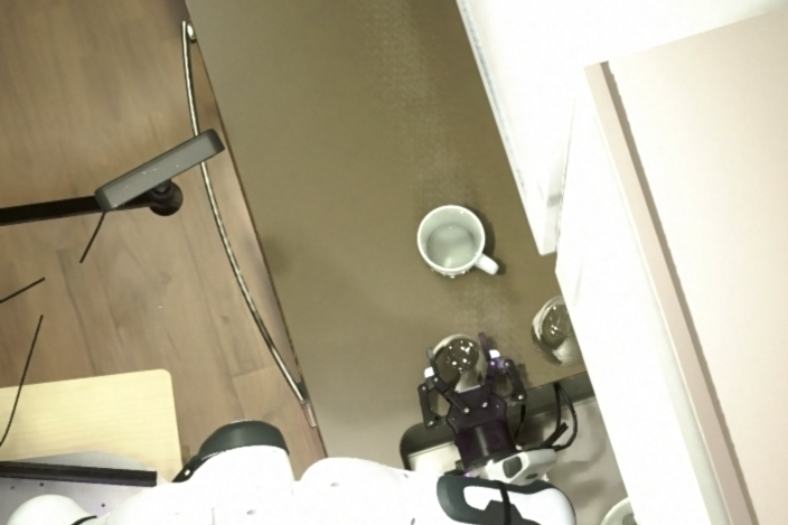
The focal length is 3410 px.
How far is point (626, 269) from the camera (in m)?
3.22
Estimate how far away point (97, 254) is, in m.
5.49
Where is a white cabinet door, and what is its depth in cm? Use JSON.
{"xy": [628, 311], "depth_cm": 337.0}
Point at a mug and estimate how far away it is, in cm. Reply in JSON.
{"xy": [453, 255], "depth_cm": 450.6}
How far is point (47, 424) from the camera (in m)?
4.70
